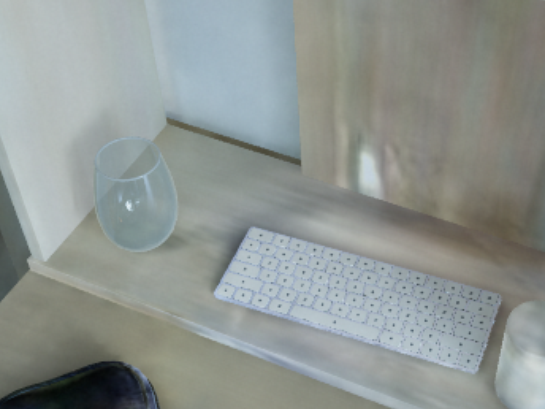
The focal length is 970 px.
(1) Of the cylinder at <544, 341> and the white keyboard at <419, 306>, which one is farther from the camera?
Solution: The white keyboard.
(2) which one closer to camera, point <509, 405> or point <309, 252>?
Solution: Point <509, 405>.
(3) Estimate, in the real 3D scene, the distance from the white keyboard at <419, 306> to the cylinder at <544, 341>. Round it.
Solution: 17 cm.
(4) Report the depth value at the clear glass vessel at <140, 197>. Round it.
Solution: 97 cm.
(5) The clear glass vessel at <140, 197> to point <509, 405>, how far? Round it.
Solution: 41 cm.
